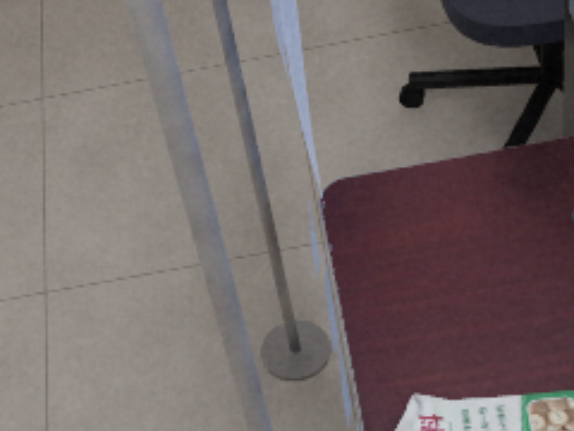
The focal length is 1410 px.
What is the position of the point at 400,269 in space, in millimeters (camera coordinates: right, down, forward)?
(157, 75, 1968)

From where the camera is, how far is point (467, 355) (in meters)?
1.861

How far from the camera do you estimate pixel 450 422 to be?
1793 millimetres

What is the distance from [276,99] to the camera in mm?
3282

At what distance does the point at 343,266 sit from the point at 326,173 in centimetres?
113.7

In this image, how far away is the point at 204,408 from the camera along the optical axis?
275.0cm

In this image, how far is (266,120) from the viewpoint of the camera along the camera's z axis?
324.0 cm

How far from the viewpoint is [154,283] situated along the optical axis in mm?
2971

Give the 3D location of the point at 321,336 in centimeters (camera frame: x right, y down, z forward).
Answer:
(6.9, 24.0, 281.1)

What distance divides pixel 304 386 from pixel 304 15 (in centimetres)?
108.1

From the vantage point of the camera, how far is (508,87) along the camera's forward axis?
10.523ft

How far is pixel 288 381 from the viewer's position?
2.765 m

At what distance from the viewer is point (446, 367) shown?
6.079 feet

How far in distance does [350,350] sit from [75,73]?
5.703 ft

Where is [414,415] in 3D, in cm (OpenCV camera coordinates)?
(16.2, 25.3, 179.2)

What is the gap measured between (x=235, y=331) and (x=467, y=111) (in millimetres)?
2106
